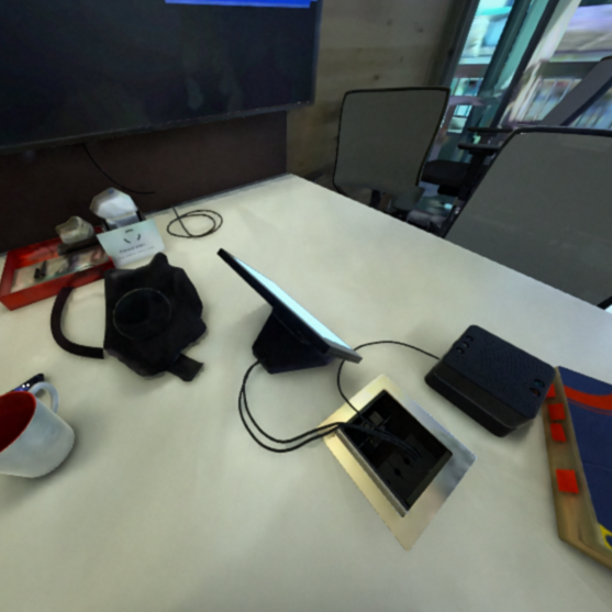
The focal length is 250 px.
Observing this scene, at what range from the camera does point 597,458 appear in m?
0.396

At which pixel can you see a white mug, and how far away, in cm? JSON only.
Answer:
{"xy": [33, 434], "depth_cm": 27.0}

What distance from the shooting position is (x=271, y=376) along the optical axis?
46.2cm

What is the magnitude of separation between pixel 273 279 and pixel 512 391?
479 mm

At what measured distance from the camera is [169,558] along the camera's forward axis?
0.297 m

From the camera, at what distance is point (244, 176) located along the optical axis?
3.345 ft

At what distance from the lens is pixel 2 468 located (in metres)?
0.258

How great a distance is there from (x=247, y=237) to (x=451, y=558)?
0.759m

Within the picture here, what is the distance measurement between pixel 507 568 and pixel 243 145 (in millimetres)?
1240

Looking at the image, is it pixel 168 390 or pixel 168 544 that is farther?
pixel 168 390

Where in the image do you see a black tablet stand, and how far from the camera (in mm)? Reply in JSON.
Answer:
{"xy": [289, 340], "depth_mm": 467}

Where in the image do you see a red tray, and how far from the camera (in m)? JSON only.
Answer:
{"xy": [37, 256], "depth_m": 0.612}

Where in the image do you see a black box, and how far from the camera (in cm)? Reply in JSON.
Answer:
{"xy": [493, 384], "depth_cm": 42.2}

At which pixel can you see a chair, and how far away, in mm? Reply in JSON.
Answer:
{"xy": [388, 134], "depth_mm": 1246}

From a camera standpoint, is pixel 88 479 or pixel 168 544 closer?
pixel 168 544

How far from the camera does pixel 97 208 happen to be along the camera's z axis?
2.087ft

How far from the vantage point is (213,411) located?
0.408 metres

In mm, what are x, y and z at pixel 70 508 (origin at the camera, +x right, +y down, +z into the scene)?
(-321, 263, 304)

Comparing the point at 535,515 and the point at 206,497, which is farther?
the point at 535,515

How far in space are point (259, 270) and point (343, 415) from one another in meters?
0.406

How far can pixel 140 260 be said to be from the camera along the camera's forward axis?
64.5 centimetres

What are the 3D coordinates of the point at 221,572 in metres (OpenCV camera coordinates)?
(-0.107, 0.297, 0.299)
